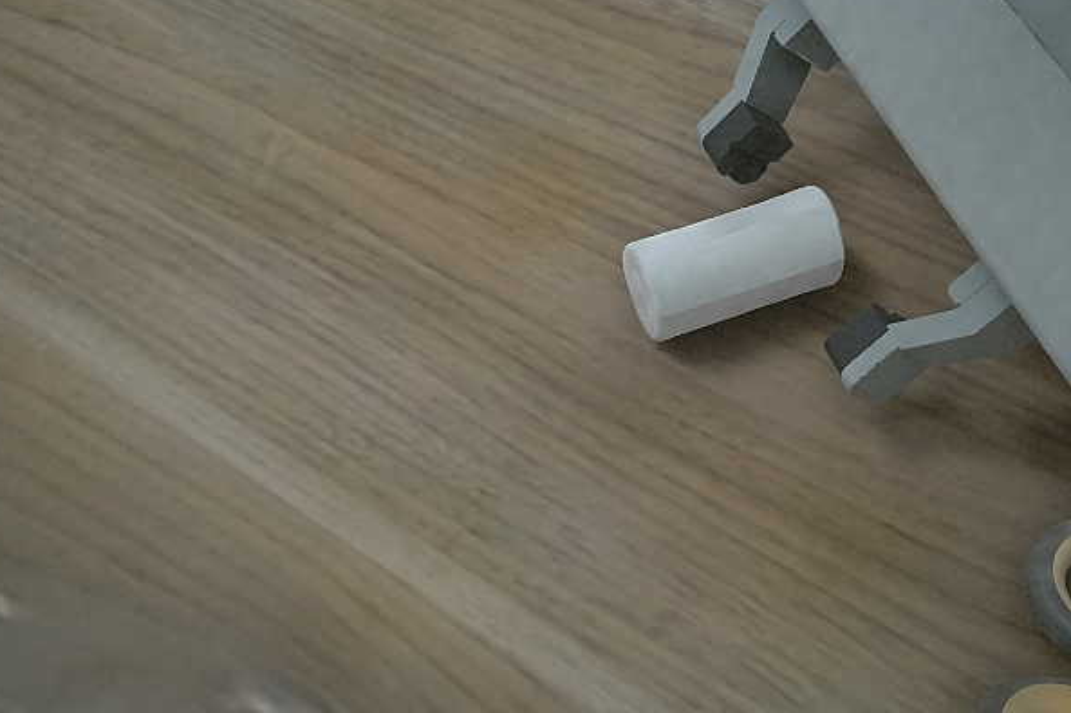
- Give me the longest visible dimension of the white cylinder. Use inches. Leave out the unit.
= 2.2
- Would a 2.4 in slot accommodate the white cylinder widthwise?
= yes
